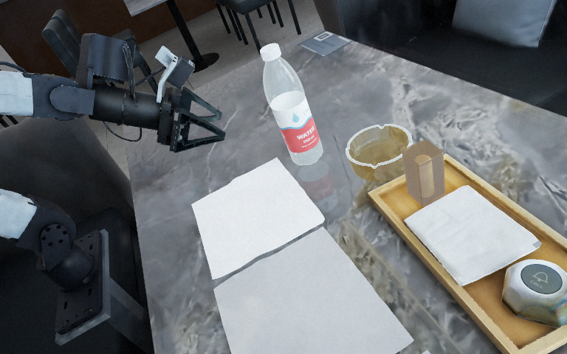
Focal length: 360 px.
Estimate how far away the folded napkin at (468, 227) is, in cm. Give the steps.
True size ≈ 11.5 cm
Opposite edges: (442, 197), (503, 266)
Size in pixels = sqrt((503 - 442)^2 + (266 - 197)^2) = 92 px
Distance from the camera = focal length * true size / size in pixels = 360 * 11.5 / 92 = 45.0 cm
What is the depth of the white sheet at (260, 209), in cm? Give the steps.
True size ≈ 19.4 cm
Opposite edges: (202, 241), (302, 188)
Size in pixels = sqrt((302 - 202)^2 + (241 - 188)^2) = 113 px
Distance from the camera = focal length * true size / size in pixels = 360 * 19.4 / 113 = 61.8 cm
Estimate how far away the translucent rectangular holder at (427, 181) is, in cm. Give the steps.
True size ≈ 5.0 cm
Opposite edges: (406, 181), (444, 179)
Size in pixels = sqrt((444 - 406)^2 + (181 - 179)^2) = 38 px
Distance from the camera = focal length * true size / size in pixels = 360 * 5.0 / 38 = 47.4 cm
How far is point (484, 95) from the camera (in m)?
0.670
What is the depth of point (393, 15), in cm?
150.4
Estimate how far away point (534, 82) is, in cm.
110.1
